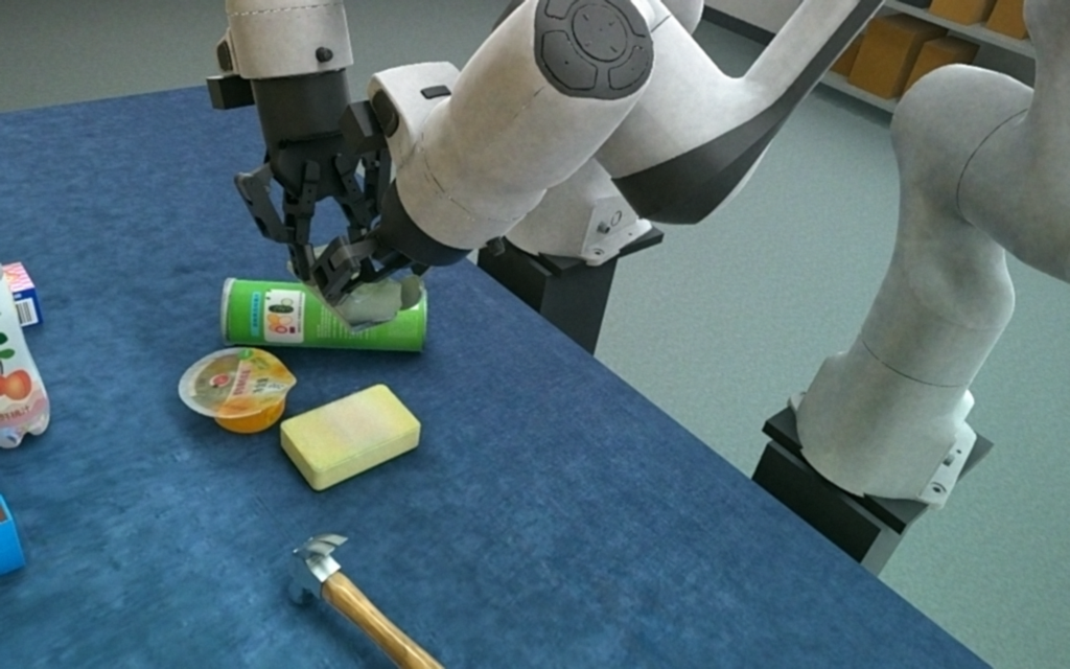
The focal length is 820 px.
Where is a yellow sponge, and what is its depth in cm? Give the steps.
Position in the image: (324, 441)
Opposite edges: (291, 462), (407, 409)
Span in pixels = √((407 − 291)² + (462 − 409)²) = 128 px
Physical span ≈ 11.6 cm
Depth = focal length × physical span / span in pixels = 820 × 11.6 / 128 = 74.3 cm
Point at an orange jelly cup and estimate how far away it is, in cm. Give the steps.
Position in the image: (238, 399)
Opposite edges: (196, 362), (283, 410)
Span in pixels = √((283 − 196)² + (410 − 362)²) = 99 px
Physical span ≈ 9.4 cm
Depth = focal length × physical span / span in pixels = 820 × 9.4 / 99 = 77.9 cm
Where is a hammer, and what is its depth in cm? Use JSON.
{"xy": [351, 603], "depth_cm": 59.4}
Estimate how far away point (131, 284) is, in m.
0.928
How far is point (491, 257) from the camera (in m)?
1.157
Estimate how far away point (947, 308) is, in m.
0.710
